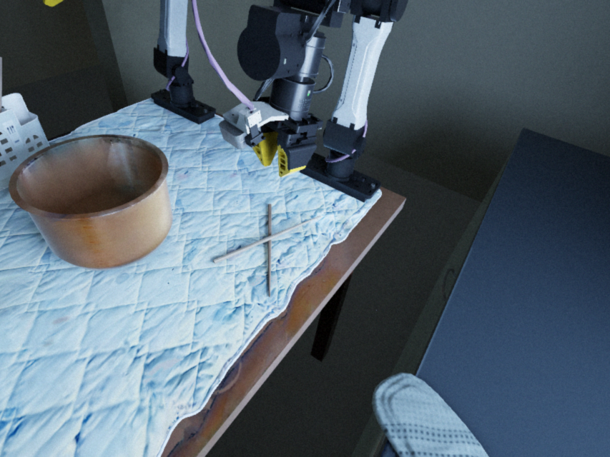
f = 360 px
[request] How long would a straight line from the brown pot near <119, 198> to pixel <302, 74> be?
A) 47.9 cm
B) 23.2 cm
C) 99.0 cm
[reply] A) 47.9 cm
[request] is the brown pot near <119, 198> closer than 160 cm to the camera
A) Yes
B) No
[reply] A) Yes
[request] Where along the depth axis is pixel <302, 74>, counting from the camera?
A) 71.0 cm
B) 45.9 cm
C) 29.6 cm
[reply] B) 45.9 cm
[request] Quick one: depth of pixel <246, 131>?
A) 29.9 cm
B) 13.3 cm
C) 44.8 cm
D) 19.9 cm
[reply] C) 44.8 cm
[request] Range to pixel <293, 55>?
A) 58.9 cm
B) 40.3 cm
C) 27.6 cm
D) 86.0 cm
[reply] B) 40.3 cm
